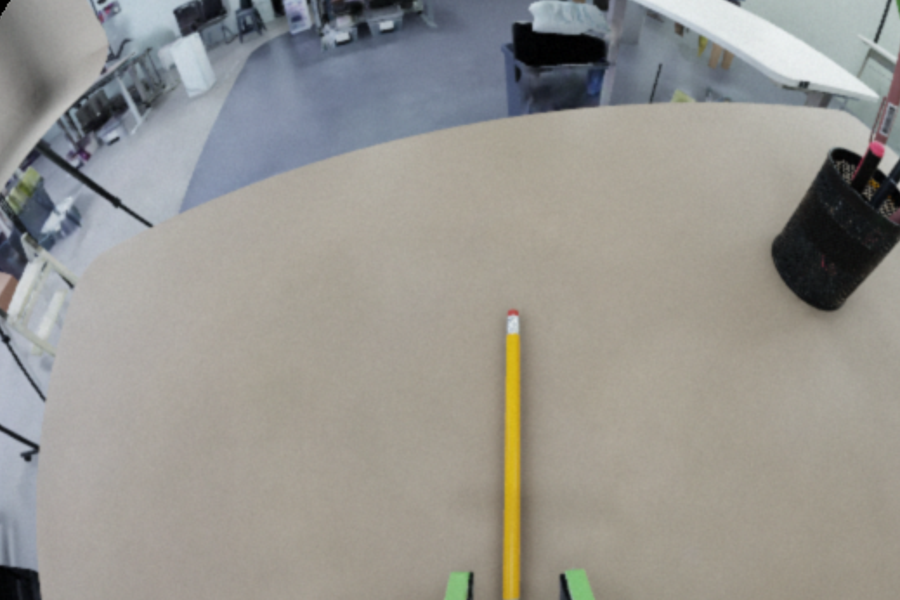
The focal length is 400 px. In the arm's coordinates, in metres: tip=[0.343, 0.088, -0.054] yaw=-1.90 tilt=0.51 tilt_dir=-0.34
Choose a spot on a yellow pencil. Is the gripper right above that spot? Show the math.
Yellow pencil: at (514, 554)
Spot straight below the gripper: (513, 583)
Offset right in the image ~ 0.001 m
Offset up in the image ~ 0.014 m
Image right, in the arm's axes = (cos(yaw), sin(yaw)) = (cos(-1.90), sin(-1.90)) = (-0.323, -0.946)
Image up, in the arm's axes = (-sin(yaw), cos(yaw)) = (0.946, -0.323)
Move = offset right * image right + offset up * image up = 0.001 * (-0.323, -0.946) + 0.014 * (0.946, -0.323) = (0.013, -0.005) m
Target = tip + move = (0.343, 0.088) + (0.013, -0.005) = (0.356, 0.083) m
Distance to move = sqrt(0.013**2 + (-0.005)**2) = 0.014 m
Lined up (within 0.02 m)? 0.014 < 0.02, so yes
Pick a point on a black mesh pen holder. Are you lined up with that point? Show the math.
Black mesh pen holder: at (795, 243)
Spot straight below the gripper: (513, 583)
Offset right in the image ~ 0.213 m
Offset up in the image ~ 0.193 m
Image right, in the arm's axes = (cos(yaw), sin(yaw)) = (cos(-1.90), sin(-1.90)) = (-0.323, -0.946)
Image up, in the arm's axes = (-sin(yaw), cos(yaw)) = (0.946, -0.323)
Move = offset right * image right + offset up * image up = 0.213 * (-0.323, -0.946) + 0.193 * (0.946, -0.323) = (0.114, -0.264) m
Target = tip + move = (0.343, 0.088) + (0.114, -0.264) = (0.457, -0.176) m
Distance to move = sqrt(0.114**2 + (-0.264)**2) = 0.288 m
Lined up (within 0.02 m)? 0.288 >= 0.02, so no
